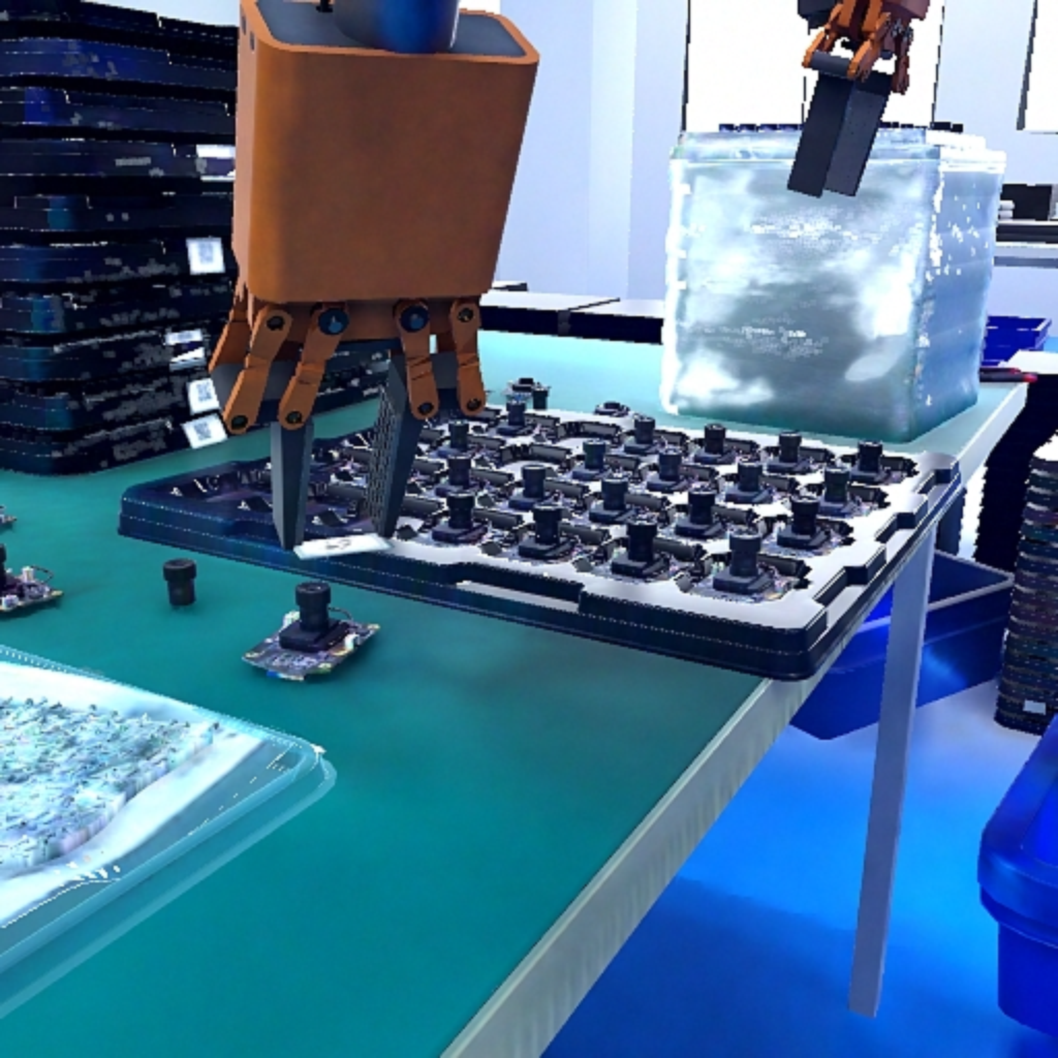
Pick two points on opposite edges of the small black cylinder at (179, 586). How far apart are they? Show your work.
True size ≈ 2.2 cm
Opposite edges: (179, 557), (179, 607)
Size in the image = 607 - 557 = 50 px
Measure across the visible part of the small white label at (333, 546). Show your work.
True size ≈ 3.8 cm
Opposite edges: (295, 551), (388, 540)
Size in the image = √((388 - 295)² + (551 - 540)²) = 94 px
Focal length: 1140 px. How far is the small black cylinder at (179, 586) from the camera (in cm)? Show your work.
Depth = focal length · true size / size in the image = 1140 · 2.2 / 50 = 50.2 cm
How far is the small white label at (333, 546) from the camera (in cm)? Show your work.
Depth = focal length · true size / size in the image = 1140 · 3.8 / 94 = 46.1 cm
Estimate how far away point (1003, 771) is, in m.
1.92
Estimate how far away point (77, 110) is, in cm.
69.5
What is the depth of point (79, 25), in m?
0.70
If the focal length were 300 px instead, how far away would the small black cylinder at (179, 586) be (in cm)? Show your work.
Depth = focal length · true size / size in the image = 300 · 2.2 / 50 = 13.2 cm
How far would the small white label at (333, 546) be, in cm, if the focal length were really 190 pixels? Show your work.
Depth = focal length · true size / size in the image = 190 · 3.8 / 94 = 7.7 cm
